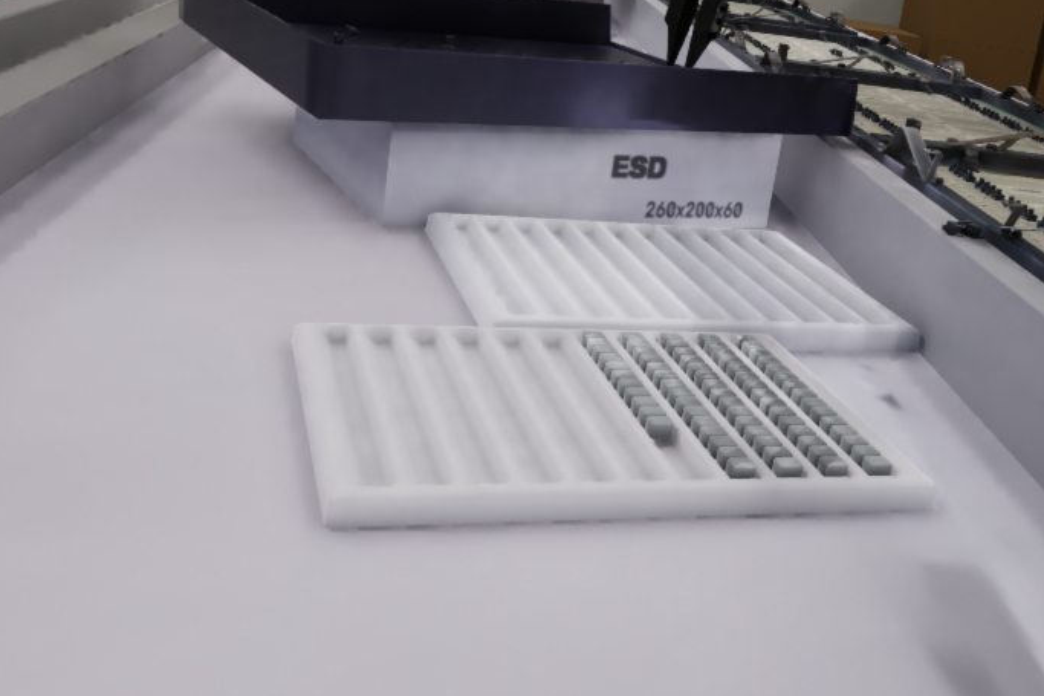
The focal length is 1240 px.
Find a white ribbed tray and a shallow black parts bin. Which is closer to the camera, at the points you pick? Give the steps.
White ribbed tray: at (696, 435), depth ≈ 46.2 cm
Shallow black parts bin: at (512, 78), depth ≈ 68.1 cm
Comparison: 46.2 < 68.1
Closer to the camera: white ribbed tray
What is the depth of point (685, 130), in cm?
75.4
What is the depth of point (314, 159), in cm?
80.4
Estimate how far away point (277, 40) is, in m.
0.683
